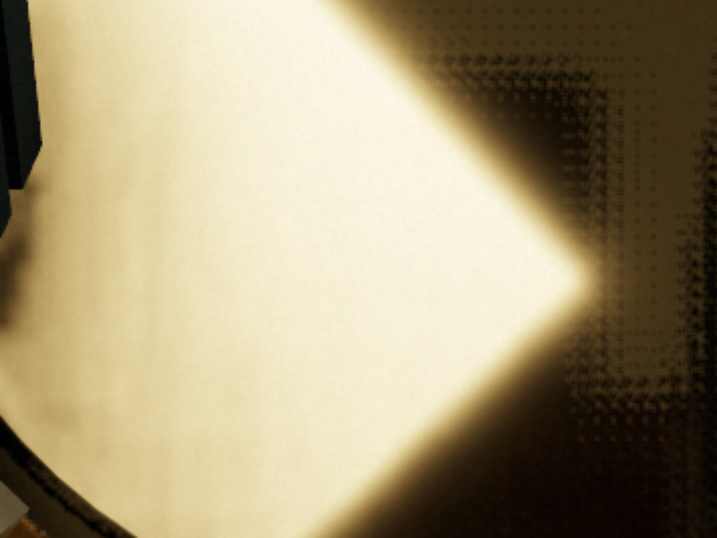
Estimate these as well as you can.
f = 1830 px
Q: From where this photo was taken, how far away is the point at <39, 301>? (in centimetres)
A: Approx. 8.5 centimetres
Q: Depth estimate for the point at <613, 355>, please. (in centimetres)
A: Approx. 8.4 centimetres
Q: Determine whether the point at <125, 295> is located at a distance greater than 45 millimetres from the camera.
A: Yep
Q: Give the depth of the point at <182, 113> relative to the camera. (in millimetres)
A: Approx. 85 millimetres
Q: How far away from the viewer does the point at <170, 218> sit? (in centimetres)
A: Approx. 8.5 centimetres
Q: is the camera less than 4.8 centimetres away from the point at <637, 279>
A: Nope
